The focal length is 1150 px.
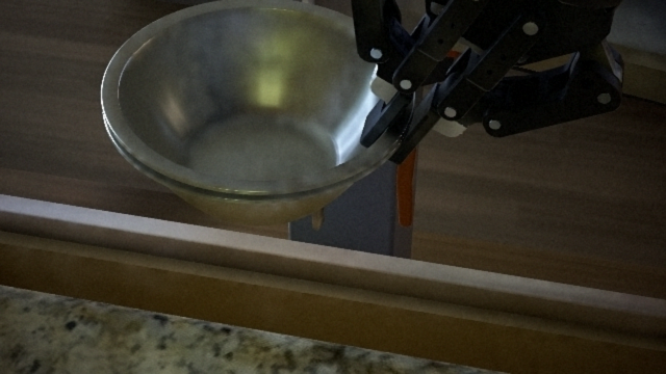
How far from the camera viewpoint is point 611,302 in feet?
2.44

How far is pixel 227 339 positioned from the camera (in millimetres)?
477

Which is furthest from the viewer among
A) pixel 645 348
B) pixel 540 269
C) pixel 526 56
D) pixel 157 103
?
pixel 540 269

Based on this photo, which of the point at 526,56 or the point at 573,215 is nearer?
the point at 526,56

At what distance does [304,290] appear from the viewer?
779 mm

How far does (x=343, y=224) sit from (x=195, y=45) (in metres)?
0.45

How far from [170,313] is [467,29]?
43.0 cm

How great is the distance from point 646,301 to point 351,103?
0.966ft

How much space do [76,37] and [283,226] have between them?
2.242 feet

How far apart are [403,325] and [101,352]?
33.8 cm

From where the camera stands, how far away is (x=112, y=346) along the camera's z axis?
18.63 inches

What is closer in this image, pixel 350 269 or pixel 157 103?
pixel 157 103

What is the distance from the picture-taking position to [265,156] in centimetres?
55.4

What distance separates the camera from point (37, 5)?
233.7cm

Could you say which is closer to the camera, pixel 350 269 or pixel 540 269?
pixel 350 269

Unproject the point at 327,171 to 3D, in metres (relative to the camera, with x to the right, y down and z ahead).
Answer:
(-0.002, -0.006, 0.477)

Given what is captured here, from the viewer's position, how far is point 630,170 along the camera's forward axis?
6.412 ft

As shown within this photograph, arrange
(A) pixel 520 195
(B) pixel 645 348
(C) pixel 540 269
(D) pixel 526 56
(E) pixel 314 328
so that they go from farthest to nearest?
1. (A) pixel 520 195
2. (C) pixel 540 269
3. (E) pixel 314 328
4. (B) pixel 645 348
5. (D) pixel 526 56

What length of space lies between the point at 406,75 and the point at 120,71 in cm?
13.4

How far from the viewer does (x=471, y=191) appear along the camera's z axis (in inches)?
75.35

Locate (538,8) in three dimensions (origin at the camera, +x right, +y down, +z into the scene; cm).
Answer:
(7.9, -6.9, 44.3)

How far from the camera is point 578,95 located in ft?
1.52

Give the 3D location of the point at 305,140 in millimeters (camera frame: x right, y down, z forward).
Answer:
(-14, -23, 564)
